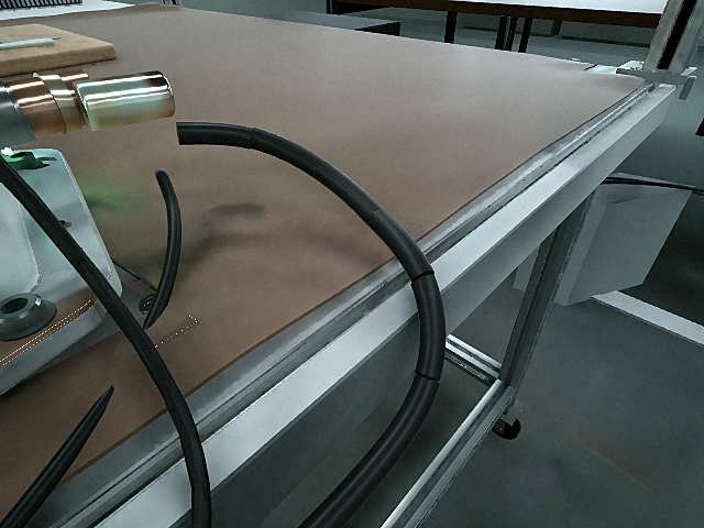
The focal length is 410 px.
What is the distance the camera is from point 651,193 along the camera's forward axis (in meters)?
1.088

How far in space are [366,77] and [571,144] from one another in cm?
25.4

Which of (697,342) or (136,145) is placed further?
(697,342)

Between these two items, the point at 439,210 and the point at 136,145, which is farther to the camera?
the point at 136,145

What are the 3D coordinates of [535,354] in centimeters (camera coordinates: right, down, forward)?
(48.9, 24.2, 109.8)

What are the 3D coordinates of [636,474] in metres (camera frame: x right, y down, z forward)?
(0.585, 0.433, 0.846)

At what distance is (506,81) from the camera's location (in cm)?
46.1

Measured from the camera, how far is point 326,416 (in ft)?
0.500

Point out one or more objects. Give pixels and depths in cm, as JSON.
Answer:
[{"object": "white knife", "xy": [19, 44], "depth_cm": 54.6}]

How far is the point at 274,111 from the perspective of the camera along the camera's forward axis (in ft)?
1.263

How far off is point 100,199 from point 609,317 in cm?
133.3

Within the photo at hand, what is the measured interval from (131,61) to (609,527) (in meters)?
1.125

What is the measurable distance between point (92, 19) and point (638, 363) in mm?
1580

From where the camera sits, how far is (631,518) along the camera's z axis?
78.1cm

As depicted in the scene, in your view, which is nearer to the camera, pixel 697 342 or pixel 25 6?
pixel 697 342

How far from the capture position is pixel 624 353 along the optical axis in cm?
109.8

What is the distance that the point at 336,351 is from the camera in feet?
0.527

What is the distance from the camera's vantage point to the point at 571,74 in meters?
0.488
